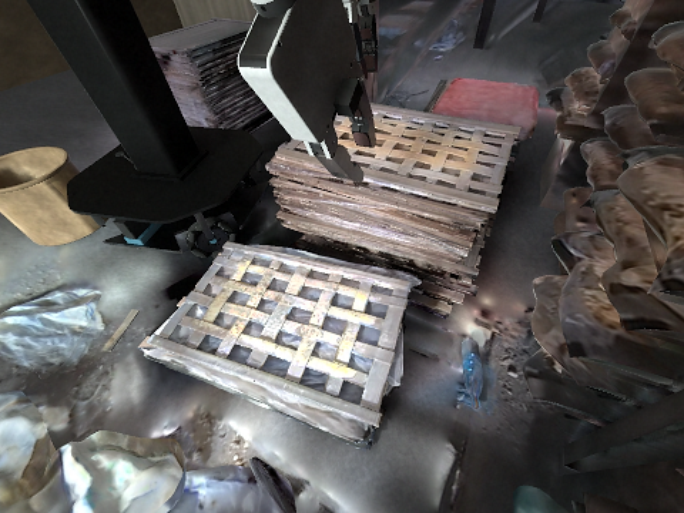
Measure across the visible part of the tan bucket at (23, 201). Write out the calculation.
Physical size ≈ 35.1 cm
Edge pixels: (13, 152), (50, 246)
Size in the image = sqrt((50 - 13)^2 + (246 - 152)^2) = 101 px
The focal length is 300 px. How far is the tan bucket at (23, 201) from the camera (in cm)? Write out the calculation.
Depth = focal length * physical size / size in the image = 300 * 35.1 / 101 = 104.3 cm
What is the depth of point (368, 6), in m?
0.745
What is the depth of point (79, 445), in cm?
62.0
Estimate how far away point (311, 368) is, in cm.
60.7
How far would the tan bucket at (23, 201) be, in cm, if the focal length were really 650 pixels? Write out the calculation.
Depth = focal length * physical size / size in the image = 650 * 35.1 / 101 = 225.9 cm
